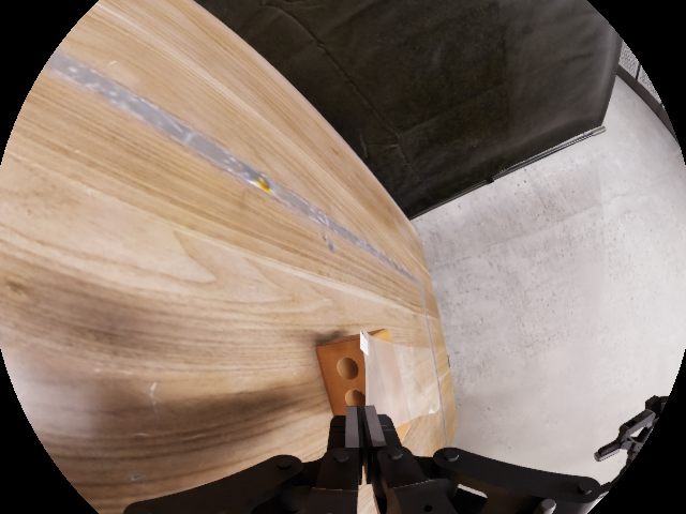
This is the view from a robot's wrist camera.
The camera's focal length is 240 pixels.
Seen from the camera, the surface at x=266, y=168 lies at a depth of 0.22 m.
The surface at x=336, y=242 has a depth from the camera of 0.29 m.
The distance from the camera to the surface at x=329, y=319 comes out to 0.23 m.
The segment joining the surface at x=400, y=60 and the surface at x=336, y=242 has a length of 0.36 m.
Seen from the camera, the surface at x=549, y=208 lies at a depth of 0.65 m.
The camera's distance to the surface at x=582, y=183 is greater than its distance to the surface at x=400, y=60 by 0.25 m.
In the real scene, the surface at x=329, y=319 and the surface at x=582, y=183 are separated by 1.04 m, point to point.
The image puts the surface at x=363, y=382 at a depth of 0.17 m.
